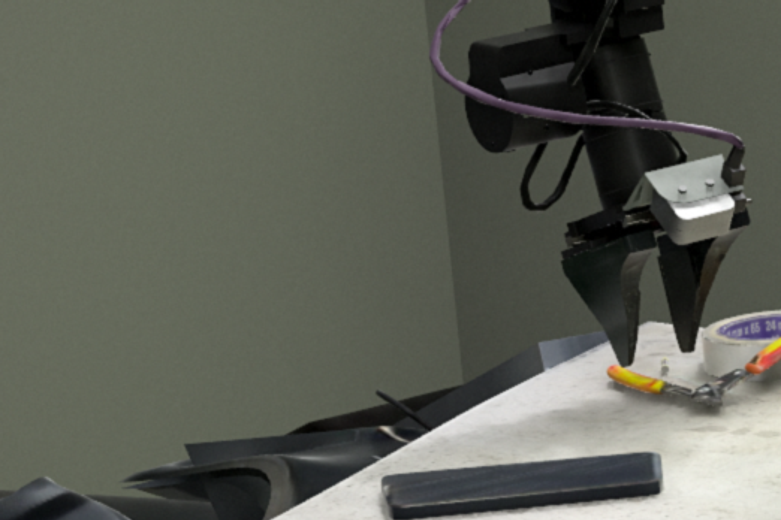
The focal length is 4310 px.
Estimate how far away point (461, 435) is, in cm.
281.0
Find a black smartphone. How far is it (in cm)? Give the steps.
Position in the image: (422, 487)
Endpoints: (383, 498), (662, 473)
Size in pixels = √((662 − 383)² + (498 − 473)²) = 280 px
Physical size ≈ 17.1 cm
Depth = focal length × physical size ÷ size in pixels = 4310 × 17.1 ÷ 280 = 263.2 cm
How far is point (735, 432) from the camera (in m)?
2.751
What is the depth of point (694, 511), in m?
2.572
